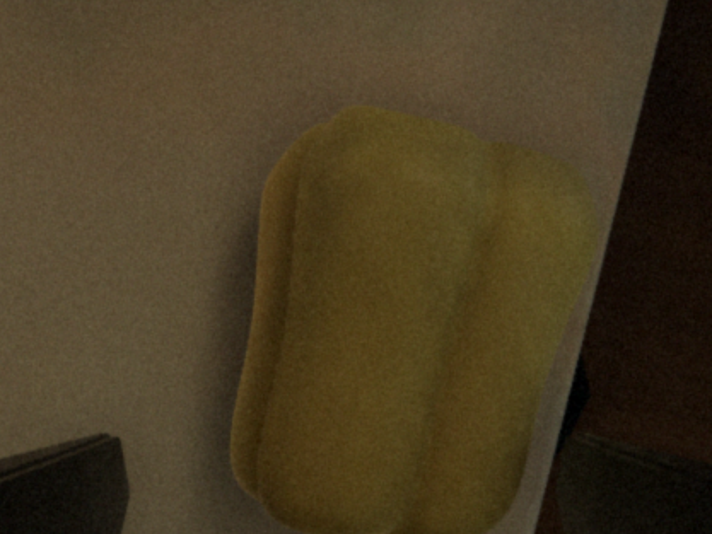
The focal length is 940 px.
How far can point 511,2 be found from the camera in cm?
16.3

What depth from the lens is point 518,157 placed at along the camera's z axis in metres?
0.120

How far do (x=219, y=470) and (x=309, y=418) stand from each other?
44 millimetres

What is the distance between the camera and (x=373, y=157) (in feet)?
0.373

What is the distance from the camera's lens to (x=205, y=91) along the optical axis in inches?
6.13

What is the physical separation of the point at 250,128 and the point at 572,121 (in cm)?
5.6

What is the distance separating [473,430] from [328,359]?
0.020 m

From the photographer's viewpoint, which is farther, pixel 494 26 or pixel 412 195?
pixel 494 26

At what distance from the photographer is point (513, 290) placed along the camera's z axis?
11.7 centimetres

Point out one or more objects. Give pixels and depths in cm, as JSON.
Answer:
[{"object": "yellow toy bell pepper", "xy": [427, 244], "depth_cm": 11.3}]

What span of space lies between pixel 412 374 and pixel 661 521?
0.034 meters

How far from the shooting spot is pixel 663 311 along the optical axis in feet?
0.874

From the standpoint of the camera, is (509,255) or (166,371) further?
(166,371)

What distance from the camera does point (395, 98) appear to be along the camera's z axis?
159mm

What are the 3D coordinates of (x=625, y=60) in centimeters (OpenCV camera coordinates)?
(4.7, -3.6, 16.4)

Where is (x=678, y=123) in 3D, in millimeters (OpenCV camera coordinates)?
(93, -42, 271)

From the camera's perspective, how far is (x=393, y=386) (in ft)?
0.372
